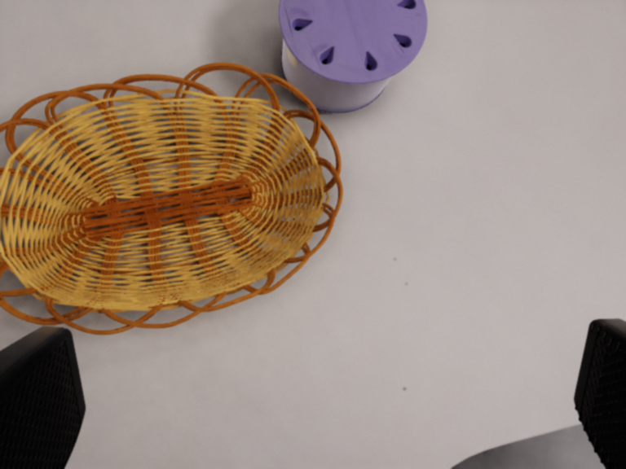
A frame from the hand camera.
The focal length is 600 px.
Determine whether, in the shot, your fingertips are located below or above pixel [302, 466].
The fingertips appear above pixel [302, 466] in the shot.

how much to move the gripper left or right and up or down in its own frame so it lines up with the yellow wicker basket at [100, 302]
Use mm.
Shift 103mm left and 73mm down.

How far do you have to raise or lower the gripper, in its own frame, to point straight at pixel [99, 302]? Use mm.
Move 73mm down.

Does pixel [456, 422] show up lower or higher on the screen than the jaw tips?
In the camera image, pixel [456, 422] appears lower than the jaw tips.

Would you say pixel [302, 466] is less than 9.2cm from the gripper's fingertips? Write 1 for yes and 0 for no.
0

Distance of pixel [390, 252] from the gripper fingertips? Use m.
0.227m away.

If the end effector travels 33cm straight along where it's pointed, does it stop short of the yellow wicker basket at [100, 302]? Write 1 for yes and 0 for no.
0

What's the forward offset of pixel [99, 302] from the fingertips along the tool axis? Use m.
Around 0.153m to go.

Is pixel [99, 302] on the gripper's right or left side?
From what I can see, left.

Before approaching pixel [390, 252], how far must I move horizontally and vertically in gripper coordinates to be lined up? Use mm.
You'd move 45mm right and 75mm down.

